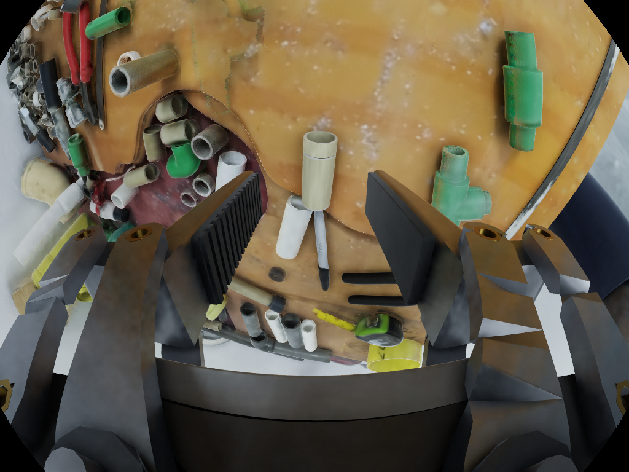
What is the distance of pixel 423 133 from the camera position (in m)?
0.155

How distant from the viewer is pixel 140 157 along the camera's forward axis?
0.820 ft

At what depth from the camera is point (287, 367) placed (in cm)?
58.8

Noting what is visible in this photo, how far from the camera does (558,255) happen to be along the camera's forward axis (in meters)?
0.031

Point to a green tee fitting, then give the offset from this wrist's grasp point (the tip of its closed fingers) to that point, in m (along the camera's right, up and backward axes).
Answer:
(463, 200), offset (0.111, 0.006, -0.047)

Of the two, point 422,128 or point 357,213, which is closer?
point 422,128

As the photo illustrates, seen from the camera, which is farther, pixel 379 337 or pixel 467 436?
pixel 379 337

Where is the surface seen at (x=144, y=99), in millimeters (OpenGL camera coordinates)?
(-165, 133, -174)

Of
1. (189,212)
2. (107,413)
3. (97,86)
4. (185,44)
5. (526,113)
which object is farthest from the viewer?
(97,86)

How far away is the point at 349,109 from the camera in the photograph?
0.157m

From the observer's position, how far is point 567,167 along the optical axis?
0.126 meters

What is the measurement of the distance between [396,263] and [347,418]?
5.5cm

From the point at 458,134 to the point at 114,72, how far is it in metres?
0.250

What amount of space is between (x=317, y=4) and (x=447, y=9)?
0.082 meters

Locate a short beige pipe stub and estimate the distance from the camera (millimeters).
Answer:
(150, 141), 201 millimeters

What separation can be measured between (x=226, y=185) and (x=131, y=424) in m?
0.081

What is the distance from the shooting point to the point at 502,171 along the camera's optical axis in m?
0.154

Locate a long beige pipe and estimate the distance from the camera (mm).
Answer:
[255, 295], 367 mm

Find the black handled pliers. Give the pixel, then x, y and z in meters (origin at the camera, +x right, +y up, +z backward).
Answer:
(357, 279), at (0.052, -0.053, -0.289)

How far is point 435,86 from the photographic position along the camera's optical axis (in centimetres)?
12.9

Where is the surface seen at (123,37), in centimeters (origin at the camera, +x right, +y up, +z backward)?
(-17.7, 18.4, -12.4)
